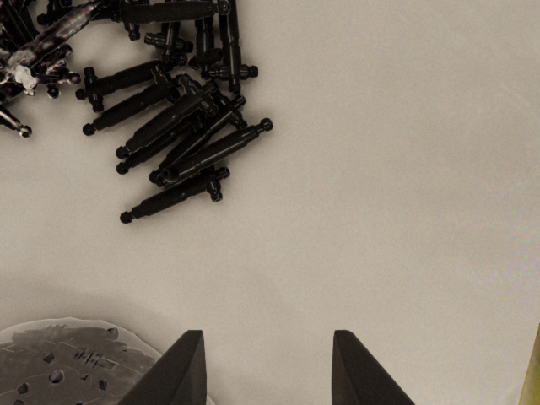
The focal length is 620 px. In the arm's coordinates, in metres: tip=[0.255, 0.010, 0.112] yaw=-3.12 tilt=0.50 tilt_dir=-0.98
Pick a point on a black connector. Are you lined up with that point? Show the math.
Black connector: at (191, 102)
Where the gripper would land: (378, 242)
Error right in the picture ~ -0.076 m
Error up in the picture ~ 0.059 m
Picture right, in the arm's axes = (cos(yaw), sin(yaw)) = (cos(-3.12), sin(-3.12)) = (-1.000, -0.022)
Picture up, in the arm's axes = (-sin(yaw), cos(yaw)) = (0.022, -1.000)
Move = error right * picture right + error up * picture up = -0.076 * (-1.000, -0.022) + 0.059 * (0.022, -1.000) = (0.077, -0.057) m
Target = tip + move = (0.255, 0.010) + (0.077, -0.057) = (0.332, -0.047) m
Length of the move = sqrt(0.077**2 + (-0.057)**2) = 0.096 m
Lined up (within 0.02 m)? 0.096 >= 0.02, so no
